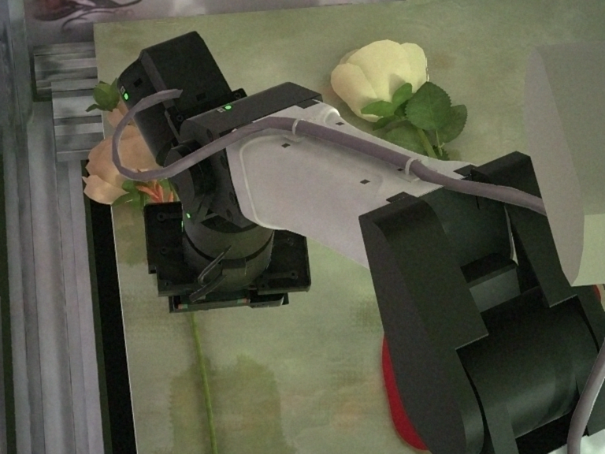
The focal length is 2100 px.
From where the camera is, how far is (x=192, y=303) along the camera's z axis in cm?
133.4

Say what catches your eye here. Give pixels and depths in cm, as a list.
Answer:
- rose (372, 69): 156.2 cm

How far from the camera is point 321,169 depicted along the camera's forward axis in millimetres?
1073

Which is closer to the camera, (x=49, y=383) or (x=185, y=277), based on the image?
(x=185, y=277)

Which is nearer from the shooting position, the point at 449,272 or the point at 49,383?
the point at 449,272

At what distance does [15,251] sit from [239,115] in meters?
0.45

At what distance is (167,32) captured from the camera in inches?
65.23

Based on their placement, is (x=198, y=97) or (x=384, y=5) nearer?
(x=198, y=97)

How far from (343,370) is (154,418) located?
0.440 ft

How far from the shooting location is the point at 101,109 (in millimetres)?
1546

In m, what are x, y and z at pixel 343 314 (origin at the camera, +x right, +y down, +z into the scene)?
(0.028, 0.061, 1.469)

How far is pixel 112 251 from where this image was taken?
1.61 metres

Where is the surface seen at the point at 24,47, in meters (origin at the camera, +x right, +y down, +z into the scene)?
(-0.210, -0.136, 1.594)

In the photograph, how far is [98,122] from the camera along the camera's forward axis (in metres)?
1.63

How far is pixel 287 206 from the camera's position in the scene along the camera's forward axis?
1.12 meters

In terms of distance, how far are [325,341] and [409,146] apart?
0.621 feet

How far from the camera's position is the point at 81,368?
150.6cm

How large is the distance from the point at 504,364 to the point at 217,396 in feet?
1.54
